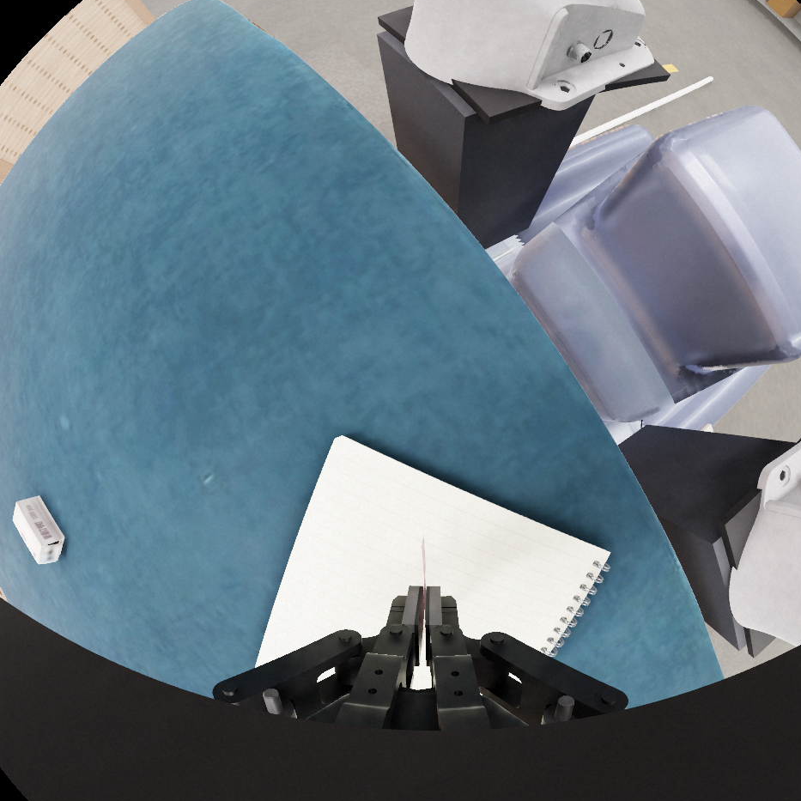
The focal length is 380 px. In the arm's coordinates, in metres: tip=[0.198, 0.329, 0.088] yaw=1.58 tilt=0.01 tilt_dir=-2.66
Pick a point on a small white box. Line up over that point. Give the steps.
Small white box: pixel (34, 534)
Going straight down, the gripper lands at: (428, 567)
Error right in the image: about -0.358 m
Error up in the image: about -0.014 m, ignoring height (the point only appears above the landing spot because of the viewpoint)
Image right, in the arm's axes = (cos(yaw), sin(yaw)) = (cos(1.58), sin(1.58)) = (-0.009, 1.000)
Image up, in the arm's axes = (-sin(yaw), cos(yaw)) = (-1.000, -0.009)
Move = error right * image right + error up * image up = -0.358 * (-0.009, 1.000) + (-0.014) * (-1.000, -0.009) = (0.017, -0.358) m
New position = tip + move = (0.198, 0.329) + (0.017, -0.358) = (0.215, -0.029) m
Distance to move = sqrt(0.017^2 + (-0.358)^2) = 0.358 m
Lined up before moving (within 0.02 m)? 0.358 >= 0.02, so no
